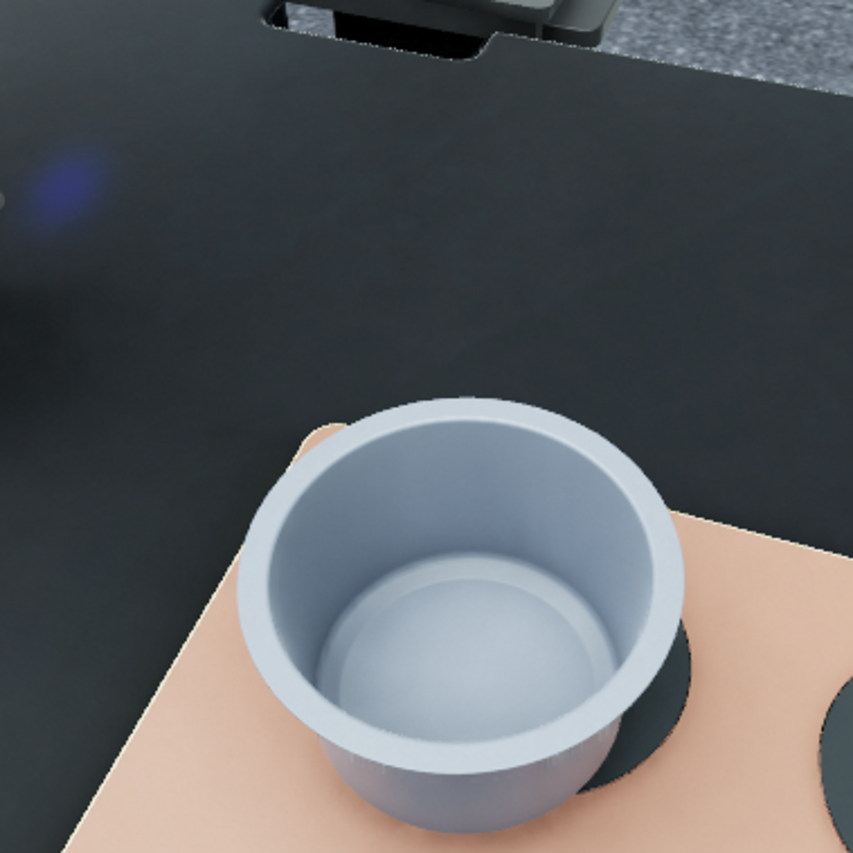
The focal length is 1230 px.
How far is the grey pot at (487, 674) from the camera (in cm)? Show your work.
True size ≈ 13.0 cm
Edge pixels: (337, 432), (602, 762)
Apparent size = √((602 - 337)² + (762 - 432)²) = 423 px
Depth = focal length · true size / apparent size = 1230 · 13.0 / 423 = 37.8 cm
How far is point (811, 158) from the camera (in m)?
0.637
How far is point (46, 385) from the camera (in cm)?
53.2
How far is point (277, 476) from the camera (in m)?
0.496
